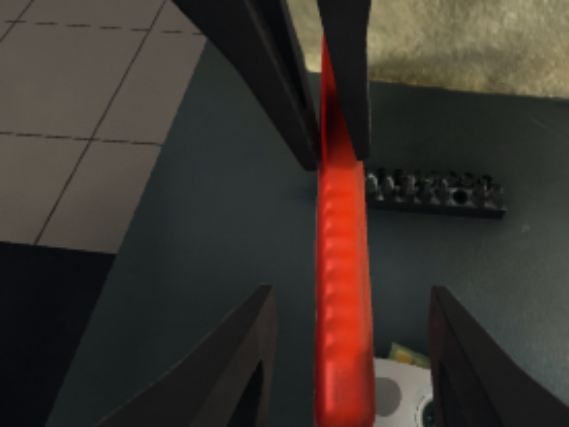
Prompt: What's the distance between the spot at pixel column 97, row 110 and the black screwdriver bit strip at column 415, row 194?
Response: 48.7 in.

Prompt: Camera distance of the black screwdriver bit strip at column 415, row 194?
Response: 8.5 in.

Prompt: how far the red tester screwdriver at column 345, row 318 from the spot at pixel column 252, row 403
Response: 0.9 in.

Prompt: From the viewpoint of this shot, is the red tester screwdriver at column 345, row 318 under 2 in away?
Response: Nope.

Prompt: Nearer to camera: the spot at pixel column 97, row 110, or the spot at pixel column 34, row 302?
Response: The spot at pixel column 34, row 302.

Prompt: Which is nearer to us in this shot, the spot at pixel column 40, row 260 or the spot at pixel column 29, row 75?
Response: The spot at pixel column 40, row 260.

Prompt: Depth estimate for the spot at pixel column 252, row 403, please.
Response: 3.8 in.

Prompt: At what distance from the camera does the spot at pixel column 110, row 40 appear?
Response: 56.6 in.

